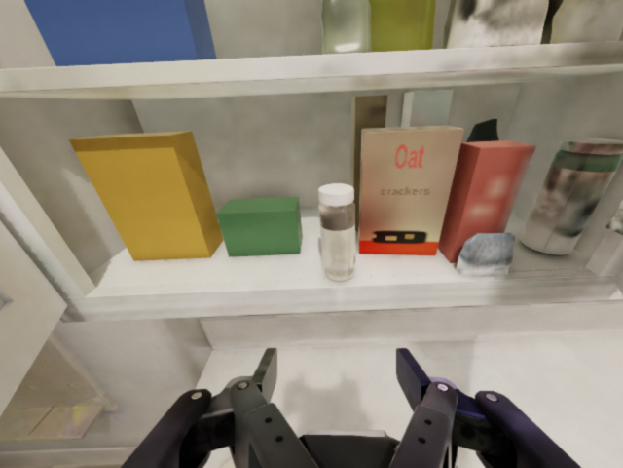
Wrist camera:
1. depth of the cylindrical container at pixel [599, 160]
26.2 cm
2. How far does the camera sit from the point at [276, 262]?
37.2 cm
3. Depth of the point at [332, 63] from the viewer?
21.7 cm
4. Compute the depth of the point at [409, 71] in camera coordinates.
21.6 cm
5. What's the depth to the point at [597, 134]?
30.4 cm
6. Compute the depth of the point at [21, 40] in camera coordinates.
31.5 cm
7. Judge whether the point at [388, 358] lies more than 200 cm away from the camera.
no
